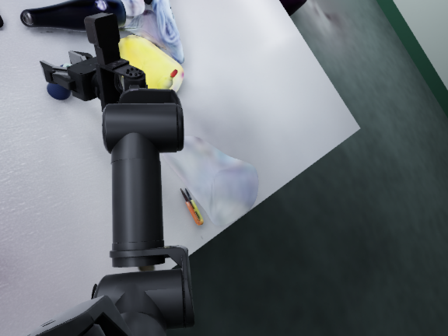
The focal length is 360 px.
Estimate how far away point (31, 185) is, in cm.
72.6
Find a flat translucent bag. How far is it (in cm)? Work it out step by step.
Pixel: (222, 178)
Edges: (189, 136), (246, 211)
Size in pixels = sqrt((246 - 189)^2 + (211 - 136)^2) = 94 px
Real size: about 27.0 cm
Depth = focal length * real size / size in pixels = 360 * 27.0 / 94 = 103.4 cm
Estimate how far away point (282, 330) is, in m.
1.871
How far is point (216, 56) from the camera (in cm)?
119.4
